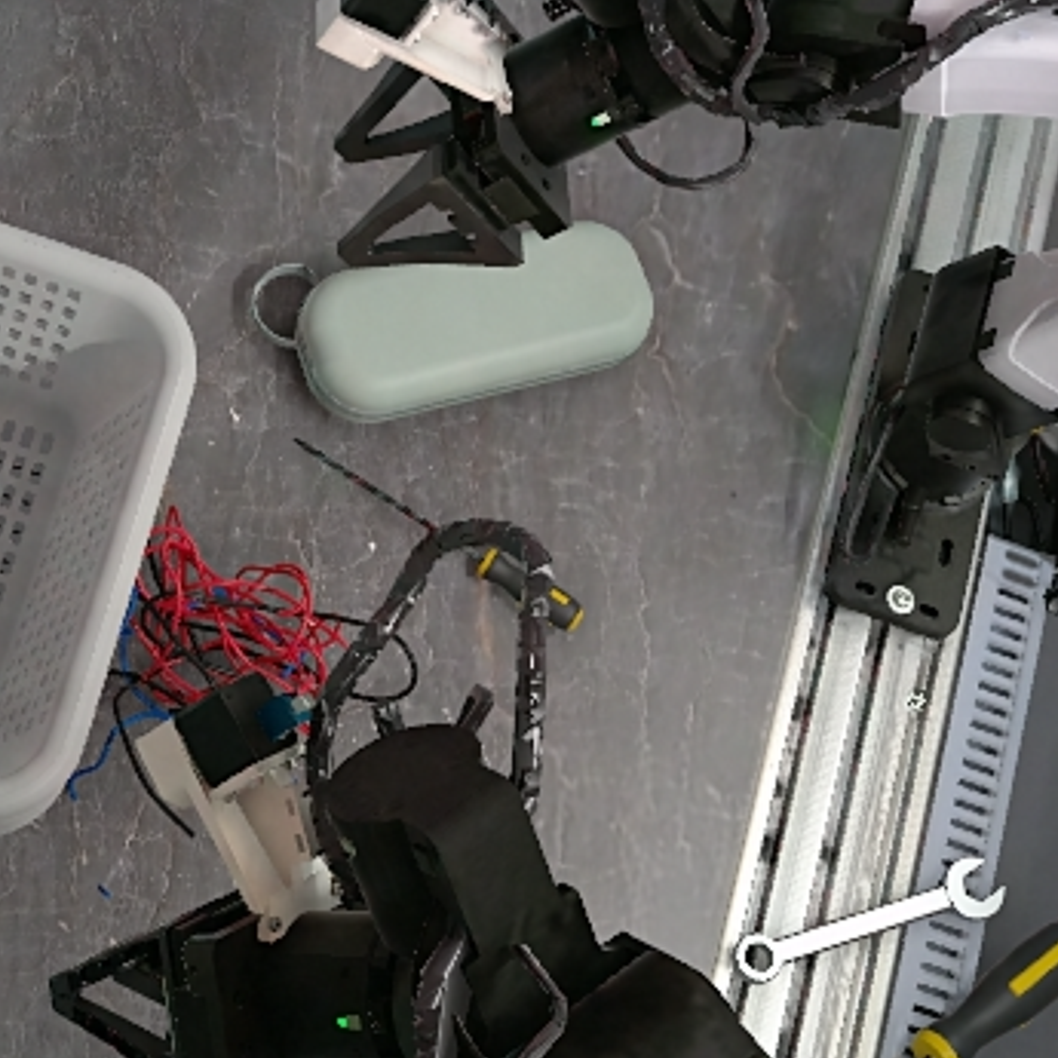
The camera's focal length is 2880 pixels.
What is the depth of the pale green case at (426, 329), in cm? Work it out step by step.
Actual size ≈ 18.7 cm
Opposite edges: (297, 348), (652, 296)
Size in pixels = sqrt((652 - 297)^2 + (348 - 296)^2) = 359 px
Distance from the camera = focal length * actual size / size in pixels = 2880 * 18.7 / 359 = 150.0 cm
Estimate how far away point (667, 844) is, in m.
1.41
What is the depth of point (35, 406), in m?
1.38
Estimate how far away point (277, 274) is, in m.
1.46
